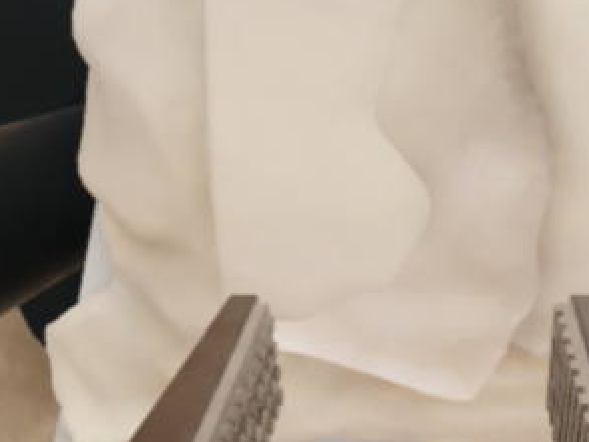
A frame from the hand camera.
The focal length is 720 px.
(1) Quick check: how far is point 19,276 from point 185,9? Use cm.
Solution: 43.6 centimeters
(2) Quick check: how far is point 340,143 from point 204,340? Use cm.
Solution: 13.1 centimeters
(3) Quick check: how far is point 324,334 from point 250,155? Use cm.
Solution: 6.8 centimeters
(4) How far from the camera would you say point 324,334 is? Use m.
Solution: 0.261 meters
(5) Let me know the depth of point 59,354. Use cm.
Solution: 39.6 centimeters
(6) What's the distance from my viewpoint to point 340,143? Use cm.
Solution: 23.6 centimeters
